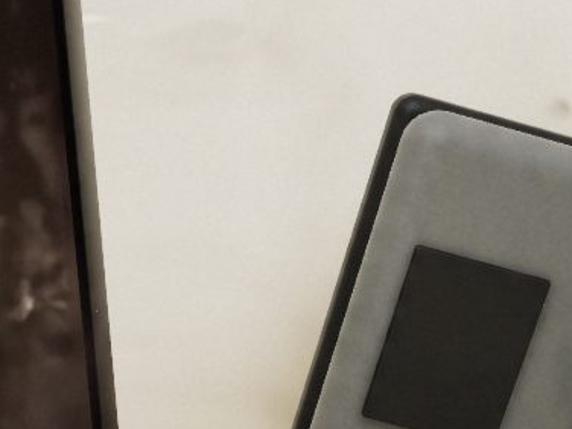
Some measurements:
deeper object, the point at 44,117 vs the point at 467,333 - The point at 467,333
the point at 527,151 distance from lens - 101.2 cm
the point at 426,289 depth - 102.2 cm
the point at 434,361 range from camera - 103.9 cm
